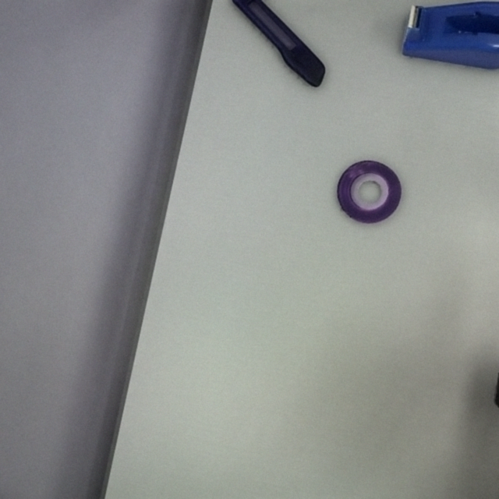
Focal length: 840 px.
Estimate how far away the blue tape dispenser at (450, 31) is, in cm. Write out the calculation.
True size ~ 6.2 cm
Edges: (450, 4), (450, 63)
Apparent size = 63 - 4 = 59 px
Distance from the camera = focal length * true size / apparent size = 840 * 6.2 / 59 = 88.3 cm
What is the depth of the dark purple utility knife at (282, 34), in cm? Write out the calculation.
True size ~ 2.6 cm
Edges: (273, 44), (290, 28)
Apparent size = sqrt((290 - 273)**2 + (44 - 28)**2) = 23 px
Distance from the camera = focal length * true size / apparent size = 840 * 2.6 / 23 = 95.0 cm
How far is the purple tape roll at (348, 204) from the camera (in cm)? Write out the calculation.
True size ~ 7.0 cm
Edges: (340, 177), (397, 206)
Apparent size = sqrt((397 - 340)**2 + (206 - 177)**2) = 64 px
Distance from the camera = focal length * true size / apparent size = 840 * 7.0 / 64 = 91.9 cm
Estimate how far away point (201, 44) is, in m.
1.061
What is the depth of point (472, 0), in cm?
94.0
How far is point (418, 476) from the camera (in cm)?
85.6
